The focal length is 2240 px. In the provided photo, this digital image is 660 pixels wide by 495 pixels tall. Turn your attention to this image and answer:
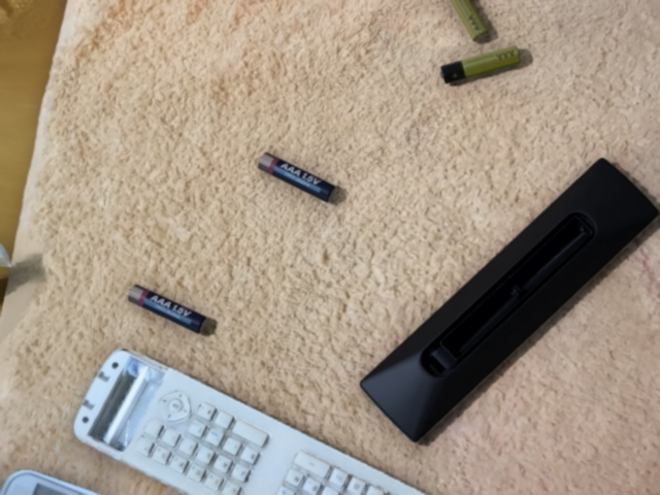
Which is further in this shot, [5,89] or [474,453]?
[5,89]

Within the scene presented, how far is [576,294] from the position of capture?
1183 mm

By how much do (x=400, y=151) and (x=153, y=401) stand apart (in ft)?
0.62

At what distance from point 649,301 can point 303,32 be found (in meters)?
0.24

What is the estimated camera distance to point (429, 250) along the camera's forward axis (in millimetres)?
1197

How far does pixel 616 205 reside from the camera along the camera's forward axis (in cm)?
117.9

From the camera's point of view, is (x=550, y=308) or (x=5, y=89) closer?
(x=550, y=308)

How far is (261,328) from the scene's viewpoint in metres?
1.19

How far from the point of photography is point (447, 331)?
1.17m

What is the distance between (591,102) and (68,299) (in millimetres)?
301

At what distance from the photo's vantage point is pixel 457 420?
117.2cm

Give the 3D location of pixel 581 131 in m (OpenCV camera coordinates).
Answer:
(0.135, -0.062, 1.205)

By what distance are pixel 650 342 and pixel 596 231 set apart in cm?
6.5

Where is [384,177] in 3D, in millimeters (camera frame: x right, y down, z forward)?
(29, -38, 1209)

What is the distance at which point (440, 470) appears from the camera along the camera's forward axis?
1.17 metres

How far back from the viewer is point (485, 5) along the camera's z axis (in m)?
1.23
